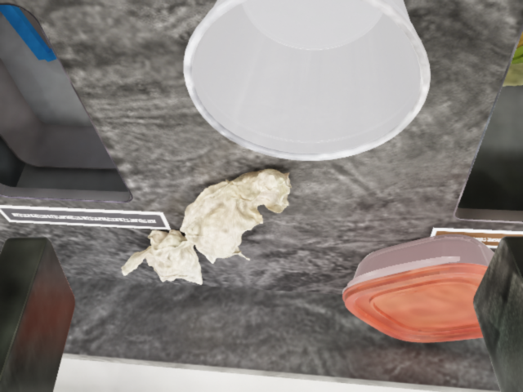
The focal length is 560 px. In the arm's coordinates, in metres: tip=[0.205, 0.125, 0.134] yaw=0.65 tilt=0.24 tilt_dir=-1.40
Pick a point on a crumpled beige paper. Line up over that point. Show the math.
Crumpled beige paper: at (224, 220)
Spot straight below the gripper: above the image
Offset right in the image ~ -0.052 m
Offset up in the image ~ -0.305 m
Image right, in the arm's axes = (cos(yaw), sin(yaw)) = (cos(0.65), sin(0.65)) = (0.796, 0.605)
Image up, in the arm's axes = (-sin(yaw), cos(yaw)) = (-0.605, 0.796)
Move = offset right * image right + offset up * image up = -0.052 * (0.796, 0.605) + (-0.305) * (-0.605, 0.796) = (0.143, -0.274) m
Goal = tip + move = (0.205, 0.125) + (0.143, -0.274) = (0.348, -0.149) m
Distance to move = sqrt(0.143**2 + (-0.274)**2) = 0.309 m
Already lined up (within 0.02 m)? 0.309 >= 0.02, so no
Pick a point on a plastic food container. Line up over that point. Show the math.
Plastic food container: at (394, 258)
Spot straight below the gripper: above the image
Offset right in the image ~ 0.104 m
Offset up in the image ~ -0.379 m
Image right, in the arm's axes = (cos(yaw), sin(yaw)) = (cos(0.65), sin(0.65)) = (0.796, 0.605)
Image up, in the arm's axes = (-sin(yaw), cos(yaw)) = (-0.605, 0.796)
Move = offset right * image right + offset up * image up = 0.104 * (0.796, 0.605) + (-0.379) * (-0.605, 0.796) = (0.312, -0.239) m
Goal = tip + move = (0.205, 0.125) + (0.312, -0.239) = (0.517, -0.114) m
Distance to move = sqrt(0.312**2 + (-0.239)**2) = 0.393 m
Already lined up (within 0.02 m)? 0.393 >= 0.02, so no
